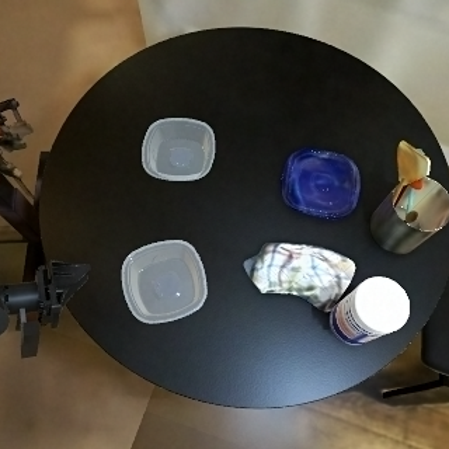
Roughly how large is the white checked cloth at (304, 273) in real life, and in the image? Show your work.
Physical size ≈ 23.5 cm
Edges: (251, 258), (347, 286)
Size in pixels = √((347 - 251)² + (286 - 258)²) = 100 px
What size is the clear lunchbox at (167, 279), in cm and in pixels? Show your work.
Physical size ≈ 18.0 cm
Edges: (125, 294), (203, 268)
Size in pixels = √((203 - 125)² + (294 - 268)²) = 82 px
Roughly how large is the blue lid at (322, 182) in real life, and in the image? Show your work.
Physical size ≈ 19.7 cm
Edges: (282, 174), (359, 190)
Size in pixels = √((359 - 282)² + (190 - 174)²) = 79 px
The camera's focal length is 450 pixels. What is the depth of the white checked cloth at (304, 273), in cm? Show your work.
Distance from the camera = focal length · physical size / size in pixels = 450 · 23.5 / 100 = 105.8 cm
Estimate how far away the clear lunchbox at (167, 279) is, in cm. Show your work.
Distance from the camera = focal length · physical size / size in pixels = 450 · 18.0 / 82 = 98.8 cm
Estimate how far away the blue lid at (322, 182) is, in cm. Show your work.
Distance from the camera = focal length · physical size / size in pixels = 450 · 19.7 / 79 = 112.2 cm
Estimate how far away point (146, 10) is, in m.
1.84
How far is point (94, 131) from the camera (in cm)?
119.9
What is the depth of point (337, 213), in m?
1.11
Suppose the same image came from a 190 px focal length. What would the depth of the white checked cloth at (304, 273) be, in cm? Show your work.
Distance from the camera = focal length · physical size / size in pixels = 190 · 23.5 / 100 = 44.6 cm
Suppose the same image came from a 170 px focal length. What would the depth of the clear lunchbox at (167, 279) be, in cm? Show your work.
Distance from the camera = focal length · physical size / size in pixels = 170 · 18.0 / 82 = 37.3 cm
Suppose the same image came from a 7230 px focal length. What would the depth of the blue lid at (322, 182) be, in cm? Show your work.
Distance from the camera = focal length · physical size / size in pixels = 7230 · 19.7 / 79 = 1802.9 cm
